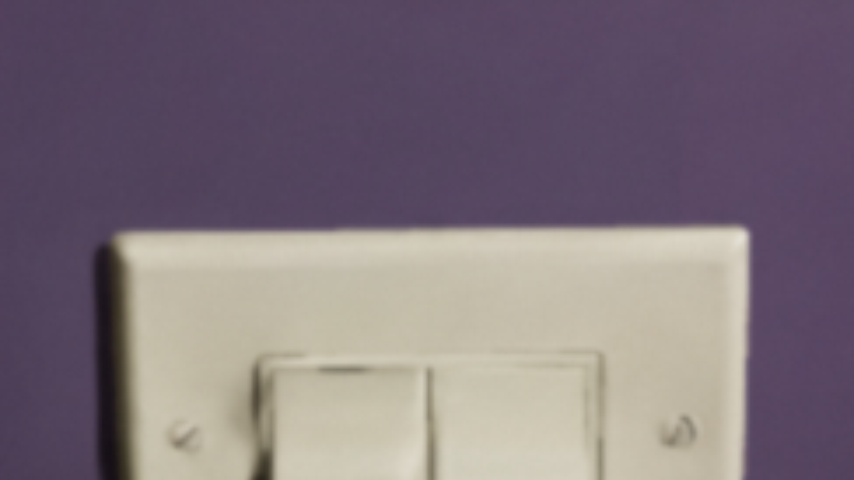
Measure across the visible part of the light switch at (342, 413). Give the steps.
Real size: about 12.4 cm
Opposite edges: (116, 413), (745, 413)
Size in the image = 745 - 116 = 629 px
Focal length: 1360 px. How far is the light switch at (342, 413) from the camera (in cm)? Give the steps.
Depth = focal length * real size / size in the image = 1360 * 12.4 / 629 = 26.8 cm
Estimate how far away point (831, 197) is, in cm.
26.9
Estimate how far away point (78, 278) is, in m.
0.272
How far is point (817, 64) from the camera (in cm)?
26.5
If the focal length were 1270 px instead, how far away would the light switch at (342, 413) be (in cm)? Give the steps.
Depth = focal length * real size / size in the image = 1270 * 12.4 / 629 = 25.0 cm
